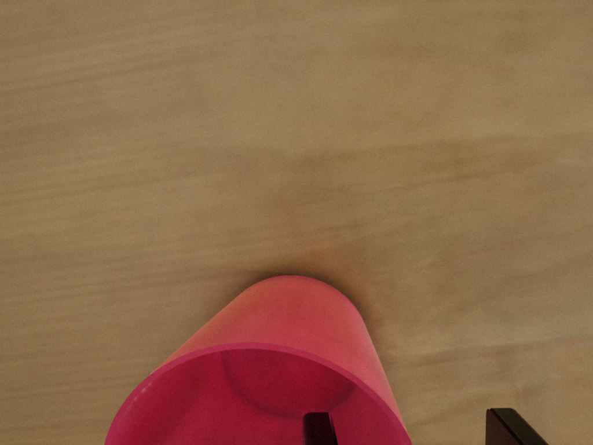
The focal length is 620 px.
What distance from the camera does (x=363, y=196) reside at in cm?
21.5

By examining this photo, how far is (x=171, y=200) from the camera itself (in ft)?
0.729

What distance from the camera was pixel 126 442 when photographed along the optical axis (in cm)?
15.9

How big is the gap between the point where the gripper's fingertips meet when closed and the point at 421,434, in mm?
79

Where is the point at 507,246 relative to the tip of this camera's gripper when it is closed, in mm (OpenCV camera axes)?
(45, -49, 55)

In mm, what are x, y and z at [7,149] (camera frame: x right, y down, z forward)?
(-104, -26, 224)

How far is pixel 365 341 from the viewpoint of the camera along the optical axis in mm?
179

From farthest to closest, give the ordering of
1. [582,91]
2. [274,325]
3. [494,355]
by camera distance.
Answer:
1. [494,355]
2. [582,91]
3. [274,325]

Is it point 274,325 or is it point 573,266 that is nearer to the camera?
point 274,325

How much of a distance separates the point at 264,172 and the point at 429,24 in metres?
0.073

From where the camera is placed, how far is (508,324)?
220 mm

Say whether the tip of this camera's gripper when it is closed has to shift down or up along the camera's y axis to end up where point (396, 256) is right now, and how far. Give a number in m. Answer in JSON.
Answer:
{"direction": "up", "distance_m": 0.045}

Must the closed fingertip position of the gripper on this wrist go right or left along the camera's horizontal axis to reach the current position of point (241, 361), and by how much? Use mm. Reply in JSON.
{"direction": "left", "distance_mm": 49}

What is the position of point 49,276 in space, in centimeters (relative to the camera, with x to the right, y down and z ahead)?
(-9.3, 2.0, 23.3)

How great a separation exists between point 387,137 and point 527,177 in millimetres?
49

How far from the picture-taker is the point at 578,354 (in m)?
0.220

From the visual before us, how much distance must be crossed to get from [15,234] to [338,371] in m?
0.150

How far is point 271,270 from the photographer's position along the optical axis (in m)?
0.224

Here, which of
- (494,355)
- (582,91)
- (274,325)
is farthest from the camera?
(494,355)

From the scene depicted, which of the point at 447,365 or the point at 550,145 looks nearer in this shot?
the point at 550,145

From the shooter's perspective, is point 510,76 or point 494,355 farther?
point 494,355

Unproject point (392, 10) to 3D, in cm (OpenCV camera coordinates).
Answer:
(3.1, -6.9, 20.1)

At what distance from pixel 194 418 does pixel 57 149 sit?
0.348 feet

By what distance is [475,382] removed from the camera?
22.6 cm

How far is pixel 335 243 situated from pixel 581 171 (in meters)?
0.086

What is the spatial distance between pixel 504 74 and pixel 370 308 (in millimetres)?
92

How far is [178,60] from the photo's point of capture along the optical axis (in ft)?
0.693
